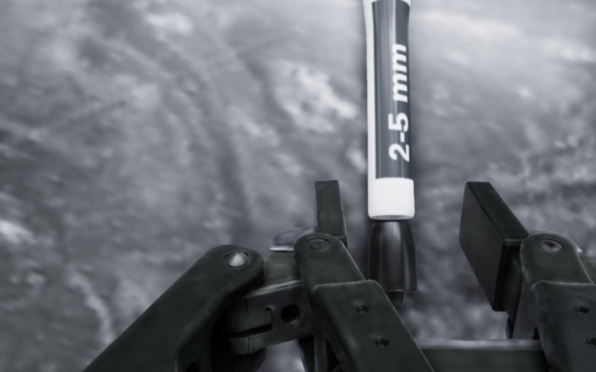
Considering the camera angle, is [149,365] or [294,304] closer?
[149,365]

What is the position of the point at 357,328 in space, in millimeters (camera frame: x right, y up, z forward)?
(9, -23, 87)

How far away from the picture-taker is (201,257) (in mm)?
117

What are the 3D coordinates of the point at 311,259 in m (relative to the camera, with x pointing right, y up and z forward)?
(0.003, -0.016, 0.115)

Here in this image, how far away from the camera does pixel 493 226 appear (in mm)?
138

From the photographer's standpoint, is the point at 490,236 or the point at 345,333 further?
the point at 490,236

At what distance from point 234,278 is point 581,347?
0.062m

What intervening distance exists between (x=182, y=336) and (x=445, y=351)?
0.045 metres

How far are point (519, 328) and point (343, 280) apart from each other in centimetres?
4.1

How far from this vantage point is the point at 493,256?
0.452 feet

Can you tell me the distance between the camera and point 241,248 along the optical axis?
0.395ft

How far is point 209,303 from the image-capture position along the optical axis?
10.1 cm

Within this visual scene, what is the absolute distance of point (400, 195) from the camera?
0.175m

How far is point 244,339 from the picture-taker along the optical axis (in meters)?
0.120

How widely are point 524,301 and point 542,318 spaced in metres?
0.019

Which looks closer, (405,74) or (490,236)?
(490,236)

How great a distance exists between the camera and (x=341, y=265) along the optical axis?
0.113 m
